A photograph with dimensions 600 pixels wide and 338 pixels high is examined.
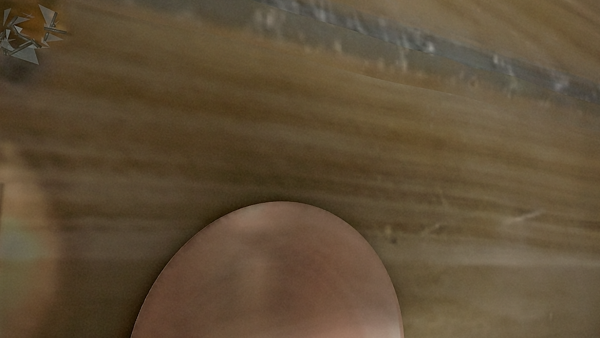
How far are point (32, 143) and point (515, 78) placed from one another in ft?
0.723

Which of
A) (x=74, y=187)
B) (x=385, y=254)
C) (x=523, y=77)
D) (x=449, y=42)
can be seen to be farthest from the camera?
(x=523, y=77)

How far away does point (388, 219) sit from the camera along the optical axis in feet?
0.696

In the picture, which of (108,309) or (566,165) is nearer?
(108,309)

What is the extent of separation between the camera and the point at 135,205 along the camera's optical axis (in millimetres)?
158

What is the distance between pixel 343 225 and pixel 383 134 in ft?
0.159

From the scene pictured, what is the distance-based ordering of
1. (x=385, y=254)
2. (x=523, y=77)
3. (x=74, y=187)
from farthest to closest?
(x=523, y=77) → (x=385, y=254) → (x=74, y=187)

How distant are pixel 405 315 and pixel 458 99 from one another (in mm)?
98

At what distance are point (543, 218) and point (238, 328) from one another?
175 millimetres

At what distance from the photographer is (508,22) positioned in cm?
27.2

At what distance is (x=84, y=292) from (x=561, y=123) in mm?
249

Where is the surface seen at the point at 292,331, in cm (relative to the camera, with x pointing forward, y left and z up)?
(17.7, 0.2, -5.3)

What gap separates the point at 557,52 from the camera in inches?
11.58

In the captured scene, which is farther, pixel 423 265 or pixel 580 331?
pixel 580 331

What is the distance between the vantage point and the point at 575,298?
0.911 ft

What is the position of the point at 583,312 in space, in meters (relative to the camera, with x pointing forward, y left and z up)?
(0.280, -0.146, -0.074)

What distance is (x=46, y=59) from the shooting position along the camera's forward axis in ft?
0.487

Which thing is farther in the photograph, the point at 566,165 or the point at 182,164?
the point at 566,165

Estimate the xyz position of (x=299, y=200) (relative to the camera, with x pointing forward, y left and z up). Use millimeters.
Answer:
(190, 0, -11)

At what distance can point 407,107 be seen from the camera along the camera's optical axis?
8.85 inches

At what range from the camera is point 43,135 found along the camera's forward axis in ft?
0.479

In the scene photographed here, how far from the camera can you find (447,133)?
0.237 meters

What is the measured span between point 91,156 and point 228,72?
5.2 centimetres
